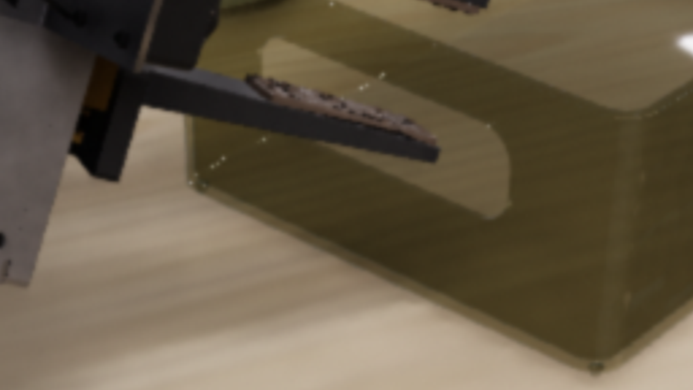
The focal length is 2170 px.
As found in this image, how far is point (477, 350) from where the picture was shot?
557 millimetres

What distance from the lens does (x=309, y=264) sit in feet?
1.940

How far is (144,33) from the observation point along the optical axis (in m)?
0.467

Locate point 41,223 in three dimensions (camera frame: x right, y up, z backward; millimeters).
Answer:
(-70, -7, -506)

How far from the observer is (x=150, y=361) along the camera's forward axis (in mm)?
550

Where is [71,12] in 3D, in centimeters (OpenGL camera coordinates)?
(-6.0, 4.0, -48.4)

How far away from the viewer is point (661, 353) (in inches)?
21.91

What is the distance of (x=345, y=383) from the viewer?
0.543 m

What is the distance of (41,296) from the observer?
1.888ft

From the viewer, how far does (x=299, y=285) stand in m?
0.582

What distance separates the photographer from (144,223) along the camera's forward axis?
608 millimetres
